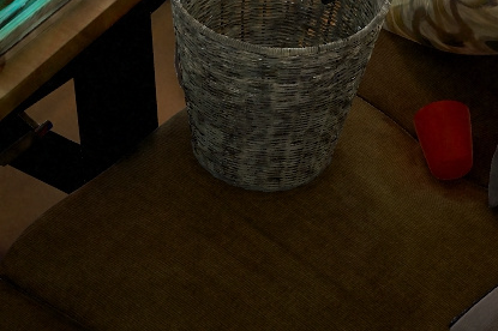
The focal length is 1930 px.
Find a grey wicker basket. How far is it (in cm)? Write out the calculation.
Pixel: (352, 52)
Endpoints: (177, 50), (365, 67)
Apparent size = √((365 - 177)² + (67 - 50)²) = 189 px
Actual size ≈ 23.8 cm
Depth = focal length · actual size / apparent size = 1930 · 23.8 / 189 = 243.0 cm
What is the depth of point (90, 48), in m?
2.449
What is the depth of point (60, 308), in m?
2.399
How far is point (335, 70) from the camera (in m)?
2.397
